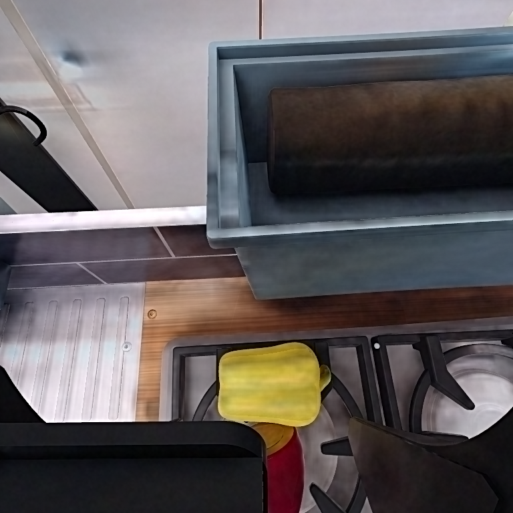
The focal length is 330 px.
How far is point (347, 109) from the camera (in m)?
0.143
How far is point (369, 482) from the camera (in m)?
0.123
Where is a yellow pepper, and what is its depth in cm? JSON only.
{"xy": [272, 374], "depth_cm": 17.5}
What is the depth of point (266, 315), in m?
0.258
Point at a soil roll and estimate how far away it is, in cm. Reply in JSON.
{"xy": [419, 149], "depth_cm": 14.6}
